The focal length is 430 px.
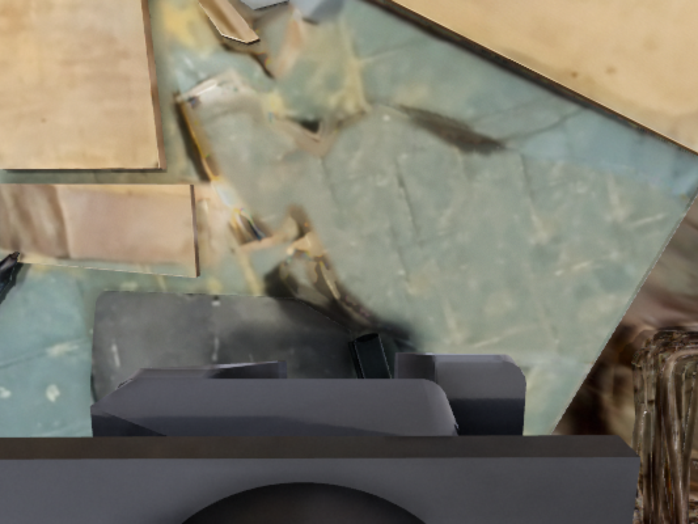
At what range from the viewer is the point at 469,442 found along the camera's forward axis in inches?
2.67

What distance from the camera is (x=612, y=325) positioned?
225mm

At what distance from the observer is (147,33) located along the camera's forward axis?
0.685 ft

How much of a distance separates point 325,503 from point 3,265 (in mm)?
237

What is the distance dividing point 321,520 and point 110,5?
238 mm

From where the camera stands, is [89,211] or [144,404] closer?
[144,404]

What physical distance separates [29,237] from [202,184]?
9.1 centimetres

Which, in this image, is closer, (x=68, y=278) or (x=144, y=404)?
(x=144, y=404)

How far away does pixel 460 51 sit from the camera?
0.685ft

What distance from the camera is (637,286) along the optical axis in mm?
222

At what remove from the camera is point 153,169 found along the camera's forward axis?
22.4cm

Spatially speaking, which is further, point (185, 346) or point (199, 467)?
point (185, 346)

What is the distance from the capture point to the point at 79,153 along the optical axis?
0.215 meters

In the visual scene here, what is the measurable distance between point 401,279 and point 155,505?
0.172 meters

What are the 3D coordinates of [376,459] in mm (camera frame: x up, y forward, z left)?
(-30, 64, -4)

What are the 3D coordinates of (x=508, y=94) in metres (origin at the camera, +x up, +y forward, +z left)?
(0.083, 0.211, -0.080)

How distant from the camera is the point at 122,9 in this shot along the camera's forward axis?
8.07 inches
